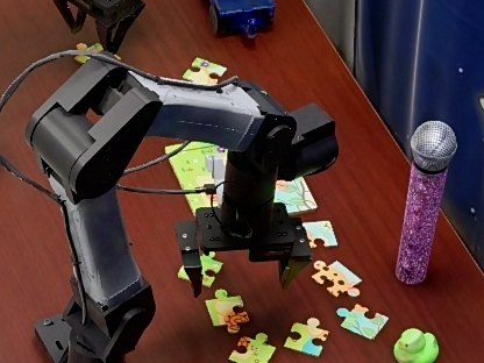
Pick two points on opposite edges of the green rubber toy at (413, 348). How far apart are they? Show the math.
True size ≈ 5.0 cm
Opposite edges: (394, 348), (438, 348)
Size in the image = 438 - 394 = 44 px
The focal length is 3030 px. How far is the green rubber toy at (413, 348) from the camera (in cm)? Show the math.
Distance from the camera = focal length · true size / size in the image = 3030 · 5.0 / 44 = 344.3 cm
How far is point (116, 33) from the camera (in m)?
3.693
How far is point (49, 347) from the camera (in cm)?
337.0
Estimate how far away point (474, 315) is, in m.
3.470
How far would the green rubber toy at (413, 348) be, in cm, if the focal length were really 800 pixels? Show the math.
Distance from the camera = focal length · true size / size in the image = 800 · 5.0 / 44 = 90.9 cm
